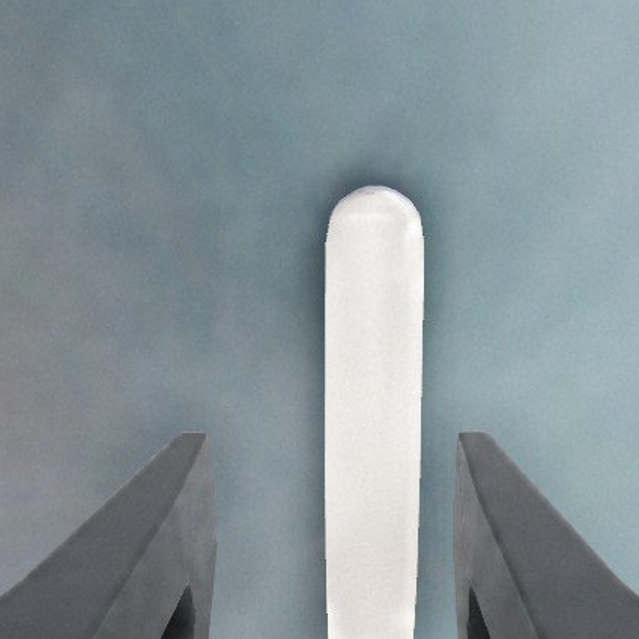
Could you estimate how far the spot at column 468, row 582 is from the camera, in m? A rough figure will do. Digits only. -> 0.09
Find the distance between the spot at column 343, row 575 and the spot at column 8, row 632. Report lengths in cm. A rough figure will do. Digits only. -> 7
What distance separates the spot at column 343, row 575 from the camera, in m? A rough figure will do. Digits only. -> 0.12
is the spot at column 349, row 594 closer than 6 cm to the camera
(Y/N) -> N
